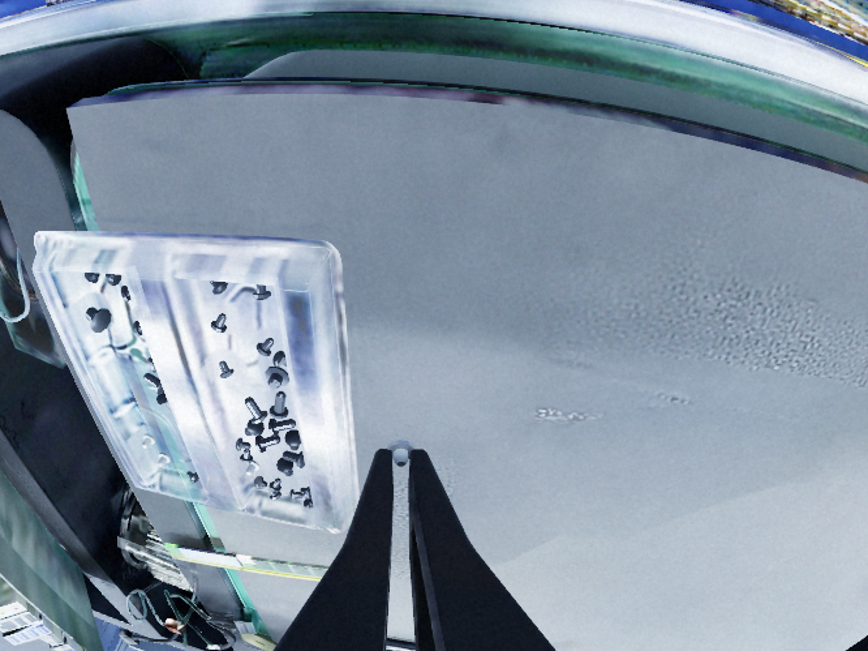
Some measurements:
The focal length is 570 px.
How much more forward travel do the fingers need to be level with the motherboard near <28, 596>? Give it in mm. Approximately 40 mm.
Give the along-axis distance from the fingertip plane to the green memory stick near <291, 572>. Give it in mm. Still 68 mm.
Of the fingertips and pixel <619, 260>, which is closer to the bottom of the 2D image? The fingertips are closer to the bottom edge than pixel <619, 260>.
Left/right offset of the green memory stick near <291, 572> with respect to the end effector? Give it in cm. Best guess: 5.5 cm to the left.
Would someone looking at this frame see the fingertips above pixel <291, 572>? Yes.
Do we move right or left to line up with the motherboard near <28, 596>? Left, that's it.
